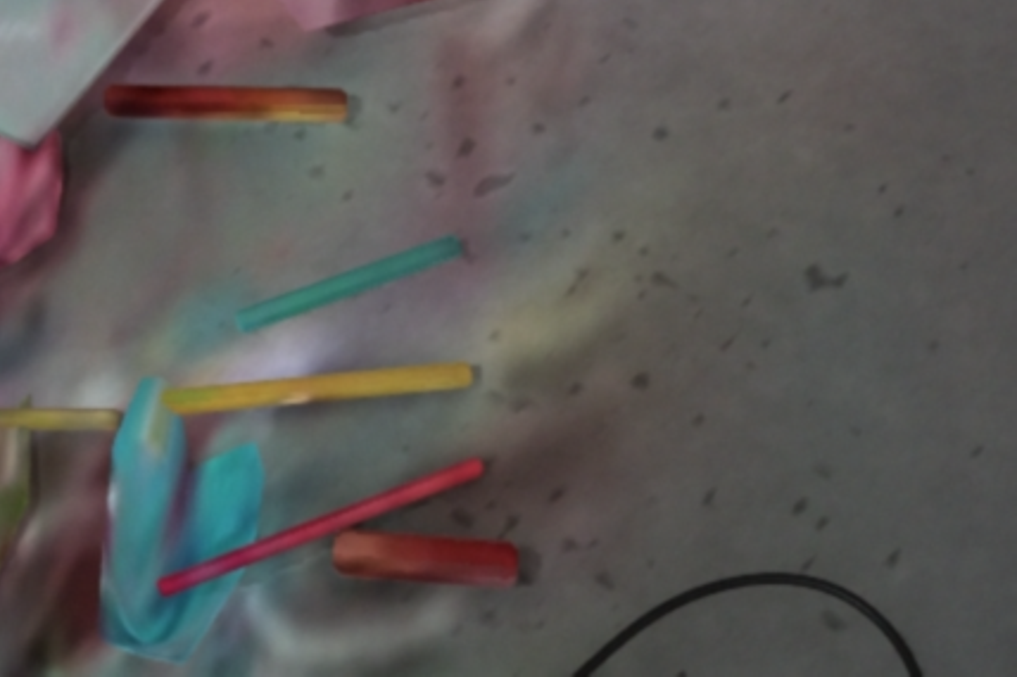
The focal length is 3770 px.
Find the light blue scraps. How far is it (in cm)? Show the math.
Position in the image: (146, 509)
Edge pixels: (107, 512), (256, 533)
Span in the image = sqrt((256 - 107)^2 + (533 - 512)^2) = 150 px
Physical span: about 5.1 cm
Depth = focal length * physical span / span in the image = 3770 * 5.1 / 150 = 128.2 cm
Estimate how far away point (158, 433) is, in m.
1.25
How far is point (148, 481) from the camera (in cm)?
123.8
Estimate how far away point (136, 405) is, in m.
1.26
